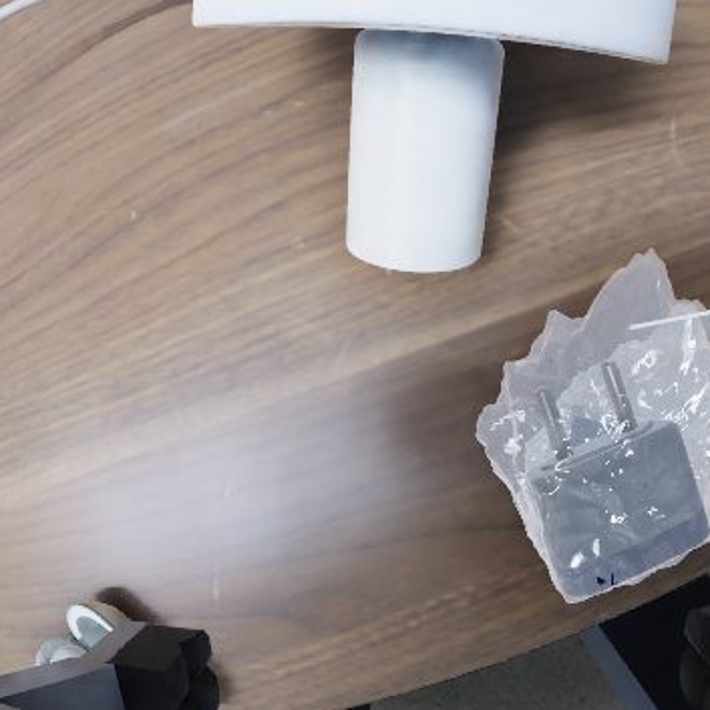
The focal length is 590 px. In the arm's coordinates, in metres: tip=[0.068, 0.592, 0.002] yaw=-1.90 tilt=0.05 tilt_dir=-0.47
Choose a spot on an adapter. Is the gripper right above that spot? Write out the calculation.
Adapter: pixel (646, 439)
Where the gripper would land: (438, 525)
Offset right in the image ≈ 0.050 m
Offset up in the image ≈ 0.029 m
Image right, in the arm's axes = (cos(yaw), sin(yaw)) = (cos(-1.90), sin(-1.90)) = (-0.323, -0.946)
Image up, in the arm's axes = (-sin(yaw), cos(yaw)) = (0.946, -0.323)
Move = offset right × image right + offset up × image up = 0.050 × (-0.323, -0.946) + 0.029 × (0.946, -0.323) = (0.011, -0.057) m
Target = tip + move = (0.068, 0.592) + (0.011, -0.057) = (0.079, 0.535) m
Distance to move = √(0.011² + (-0.057)²) = 0.058 m
Lined up (within 0.02 m)? 0.058 ≥ 0.02, so no
